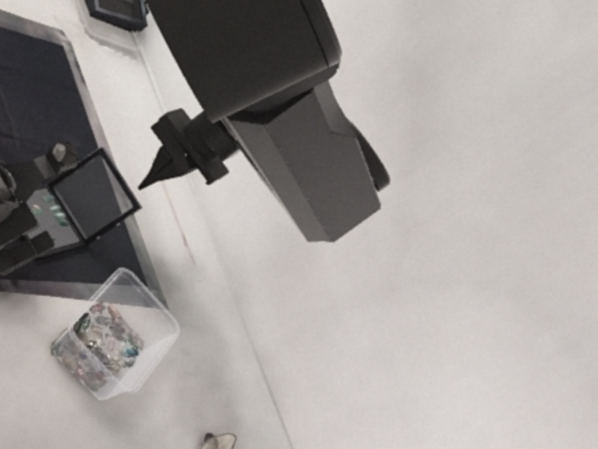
Quick one: depth of pixel 470,224? 1.43 metres
How much deeper does pixel 346,247 sit in the image than pixel 275,76? 0.77 metres
Find the depth of pixel 13,92. 1.52 metres
Compare pixel 133,128 with pixel 532,113: which one is closer to the camera? pixel 532,113
Compute the depth of pixel 336,312 in camera coordinates. 1.54 metres
Not the pixel distance, the real one: how far is pixel 133,128 from pixel 470,224? 0.55 metres
